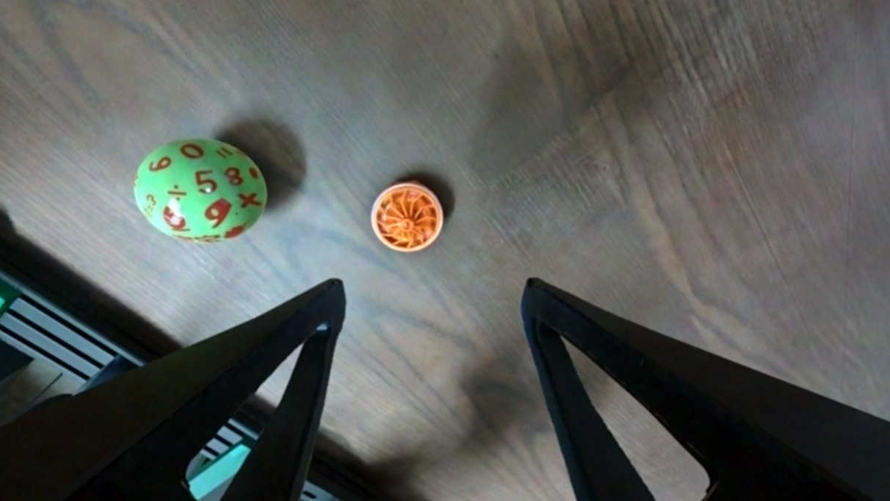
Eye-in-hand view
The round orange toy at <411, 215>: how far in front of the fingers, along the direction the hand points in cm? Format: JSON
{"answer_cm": 9.6}
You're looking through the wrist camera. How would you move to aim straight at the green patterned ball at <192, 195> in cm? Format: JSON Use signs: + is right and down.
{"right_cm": -12.7, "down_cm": -1.4}
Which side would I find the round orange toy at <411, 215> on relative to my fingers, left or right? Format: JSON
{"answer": "left"}
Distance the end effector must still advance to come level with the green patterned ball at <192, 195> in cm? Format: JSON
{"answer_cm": 6.3}
